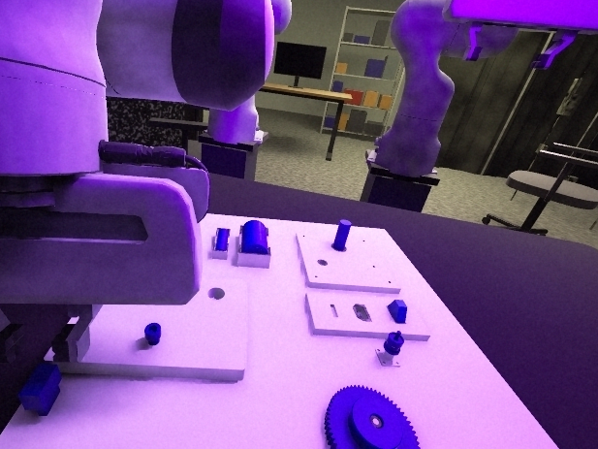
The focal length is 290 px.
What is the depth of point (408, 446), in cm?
19.3
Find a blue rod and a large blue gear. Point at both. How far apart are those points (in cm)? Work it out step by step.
Blue rod: pixel (346, 227), depth ≈ 37.9 cm
Large blue gear: pixel (397, 432), depth ≈ 19.0 cm
Difference in the image plane ≈ 12.9 cm
Depth difference = 37.9 − 19.0 = 18.9 cm
Straight-line distance = √(difference in the image plane² + depth difference²) = √(12.9² + 18.9²) = 22.9 cm
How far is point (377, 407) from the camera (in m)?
0.203
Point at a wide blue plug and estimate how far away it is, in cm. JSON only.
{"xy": [45, 389], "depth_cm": 18.6}
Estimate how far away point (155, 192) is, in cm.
15.3
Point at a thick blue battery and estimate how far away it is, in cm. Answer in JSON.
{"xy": [251, 240], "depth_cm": 35.1}
